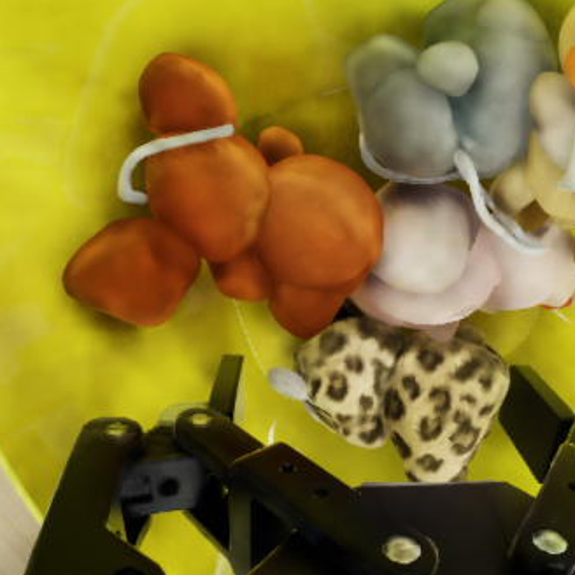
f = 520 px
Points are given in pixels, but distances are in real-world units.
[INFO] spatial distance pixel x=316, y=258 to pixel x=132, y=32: 3 inches
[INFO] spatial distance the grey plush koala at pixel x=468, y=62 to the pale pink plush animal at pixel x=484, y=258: 2 inches
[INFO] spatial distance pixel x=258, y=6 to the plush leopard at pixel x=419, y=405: 4 inches
